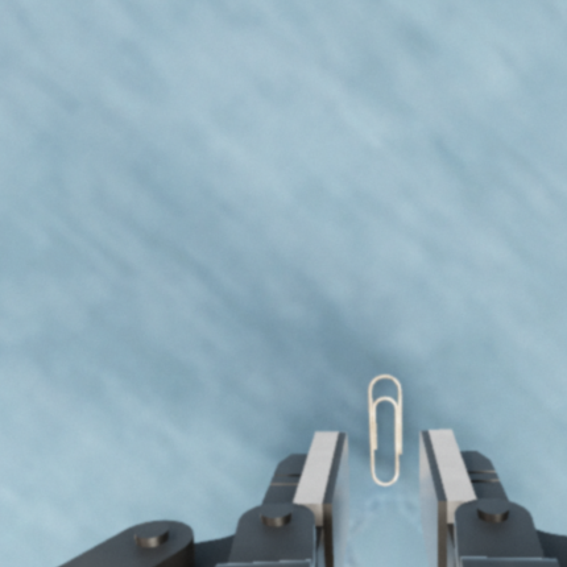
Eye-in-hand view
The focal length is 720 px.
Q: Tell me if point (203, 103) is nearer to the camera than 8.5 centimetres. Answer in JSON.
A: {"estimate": false}
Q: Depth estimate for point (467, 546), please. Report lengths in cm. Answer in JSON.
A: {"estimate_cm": 9.9}
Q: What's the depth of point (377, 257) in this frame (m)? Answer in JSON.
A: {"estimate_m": 0.163}
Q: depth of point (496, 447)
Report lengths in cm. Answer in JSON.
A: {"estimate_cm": 16.6}
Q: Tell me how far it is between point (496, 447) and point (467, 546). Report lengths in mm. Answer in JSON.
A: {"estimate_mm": 71}
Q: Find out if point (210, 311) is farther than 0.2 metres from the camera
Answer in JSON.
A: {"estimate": false}
